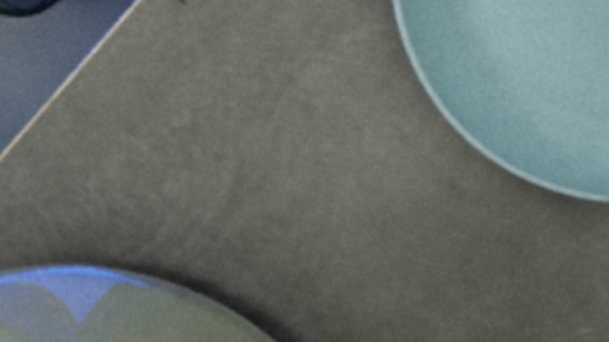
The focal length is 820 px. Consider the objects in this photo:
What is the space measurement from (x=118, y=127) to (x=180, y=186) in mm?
36

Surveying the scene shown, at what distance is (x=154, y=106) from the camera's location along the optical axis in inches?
13.76

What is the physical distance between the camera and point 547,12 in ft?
1.041

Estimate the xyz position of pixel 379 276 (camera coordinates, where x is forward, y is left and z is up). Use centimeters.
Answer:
(37.3, -3.4, -4.8)

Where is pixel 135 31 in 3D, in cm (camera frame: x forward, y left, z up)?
(33.8, 6.8, 5.6)

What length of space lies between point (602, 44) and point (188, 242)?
0.643 feet

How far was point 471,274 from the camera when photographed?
36.9cm

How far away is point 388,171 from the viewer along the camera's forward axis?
1.156ft

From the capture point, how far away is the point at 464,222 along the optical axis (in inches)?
14.13

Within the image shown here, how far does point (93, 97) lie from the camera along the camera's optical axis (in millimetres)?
350

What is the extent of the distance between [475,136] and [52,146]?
0.589ft

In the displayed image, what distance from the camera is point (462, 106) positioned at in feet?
1.051

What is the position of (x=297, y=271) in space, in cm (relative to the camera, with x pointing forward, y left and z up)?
(37.5, 0.3, -4.6)

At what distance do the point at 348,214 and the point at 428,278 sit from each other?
1.91 inches

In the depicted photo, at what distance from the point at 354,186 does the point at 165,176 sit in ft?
0.270

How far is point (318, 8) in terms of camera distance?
32.8 centimetres

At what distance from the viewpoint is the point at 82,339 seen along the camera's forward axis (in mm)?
304
